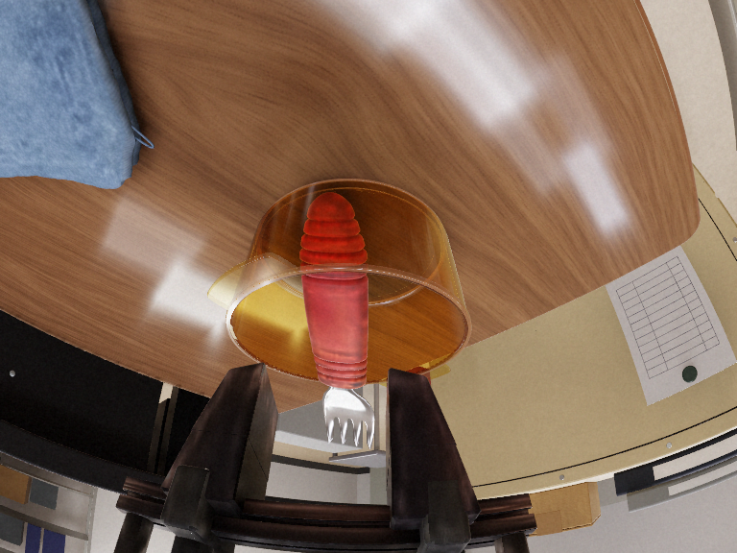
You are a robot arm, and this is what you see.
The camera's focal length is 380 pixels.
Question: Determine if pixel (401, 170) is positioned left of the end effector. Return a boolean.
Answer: False

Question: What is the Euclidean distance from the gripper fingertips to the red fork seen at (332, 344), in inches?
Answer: 1.3 inches

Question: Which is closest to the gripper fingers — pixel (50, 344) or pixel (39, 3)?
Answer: Pixel (39, 3)

